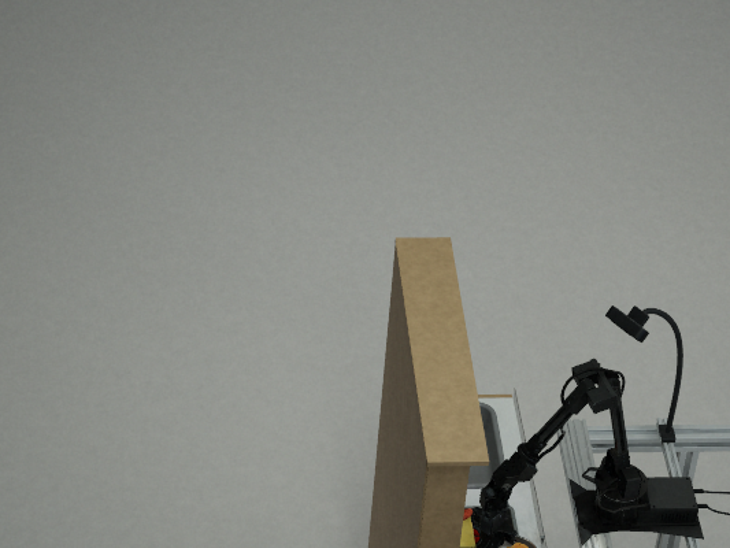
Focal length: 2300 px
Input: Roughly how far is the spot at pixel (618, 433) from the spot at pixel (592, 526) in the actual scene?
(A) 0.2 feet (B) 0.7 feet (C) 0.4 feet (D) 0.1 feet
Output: B
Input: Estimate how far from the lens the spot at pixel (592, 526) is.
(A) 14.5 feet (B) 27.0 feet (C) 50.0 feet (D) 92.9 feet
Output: A
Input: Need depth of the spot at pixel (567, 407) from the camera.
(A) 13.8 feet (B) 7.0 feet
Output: A
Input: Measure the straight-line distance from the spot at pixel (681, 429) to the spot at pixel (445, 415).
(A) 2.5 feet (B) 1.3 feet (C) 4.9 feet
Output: A
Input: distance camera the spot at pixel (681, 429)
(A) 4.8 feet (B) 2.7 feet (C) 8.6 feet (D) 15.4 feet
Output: D
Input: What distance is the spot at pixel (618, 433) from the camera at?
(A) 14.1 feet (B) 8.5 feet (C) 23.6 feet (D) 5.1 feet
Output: A
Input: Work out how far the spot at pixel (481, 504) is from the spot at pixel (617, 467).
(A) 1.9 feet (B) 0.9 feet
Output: B
